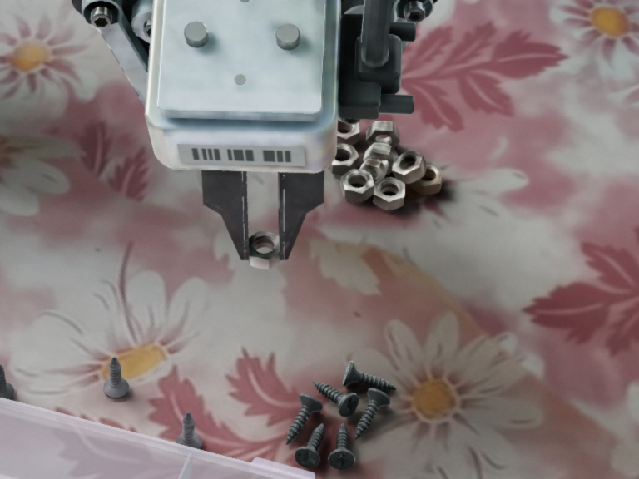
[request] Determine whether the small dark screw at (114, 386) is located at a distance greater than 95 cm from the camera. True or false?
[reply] False
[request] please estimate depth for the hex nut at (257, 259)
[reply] Approx. 57.1 cm
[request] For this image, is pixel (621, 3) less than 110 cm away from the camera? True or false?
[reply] True
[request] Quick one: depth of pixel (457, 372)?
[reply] Approx. 60.9 cm
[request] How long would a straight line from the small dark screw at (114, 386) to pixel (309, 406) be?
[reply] Approx. 6.0 cm
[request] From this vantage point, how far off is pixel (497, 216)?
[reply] Approx. 65.3 cm
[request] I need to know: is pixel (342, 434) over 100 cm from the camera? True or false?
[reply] False
